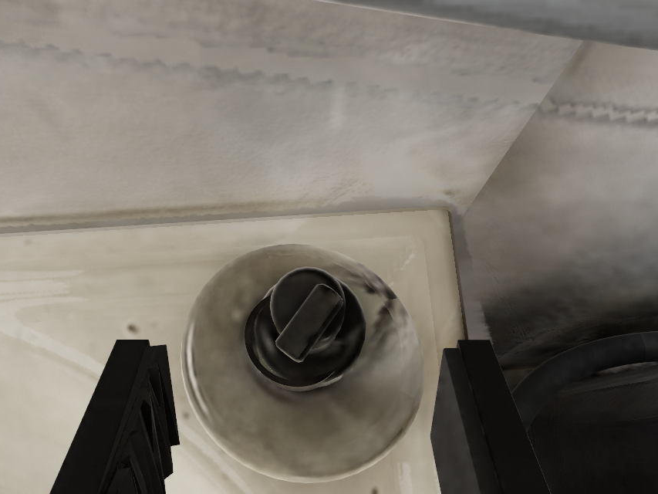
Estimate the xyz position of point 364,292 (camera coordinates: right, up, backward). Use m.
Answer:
(0.010, -0.013, -0.177)

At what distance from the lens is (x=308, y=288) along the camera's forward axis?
133 mm

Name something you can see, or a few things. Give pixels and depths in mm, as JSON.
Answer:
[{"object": "dark grey drain hose", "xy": [537, 387], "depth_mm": 462}]

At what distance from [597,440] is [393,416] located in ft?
1.007

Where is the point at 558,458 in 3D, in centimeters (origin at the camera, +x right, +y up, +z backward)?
(17.4, -16.0, -48.2)

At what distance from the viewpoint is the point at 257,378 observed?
0.542 ft

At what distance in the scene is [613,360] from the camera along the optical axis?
46.3 centimetres

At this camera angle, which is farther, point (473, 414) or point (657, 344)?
point (657, 344)

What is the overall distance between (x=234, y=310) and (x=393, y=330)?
44 millimetres

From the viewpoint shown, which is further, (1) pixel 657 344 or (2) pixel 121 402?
(1) pixel 657 344

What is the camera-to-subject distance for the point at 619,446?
39.4 centimetres

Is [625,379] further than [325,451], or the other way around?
[625,379]

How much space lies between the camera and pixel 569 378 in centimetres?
46.7

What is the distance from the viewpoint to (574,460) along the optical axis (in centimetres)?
45.5

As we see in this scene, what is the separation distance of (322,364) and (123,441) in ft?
0.195

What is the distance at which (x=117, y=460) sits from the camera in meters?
0.102

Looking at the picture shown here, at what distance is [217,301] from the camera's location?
0.582 ft

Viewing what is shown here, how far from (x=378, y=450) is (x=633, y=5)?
128mm
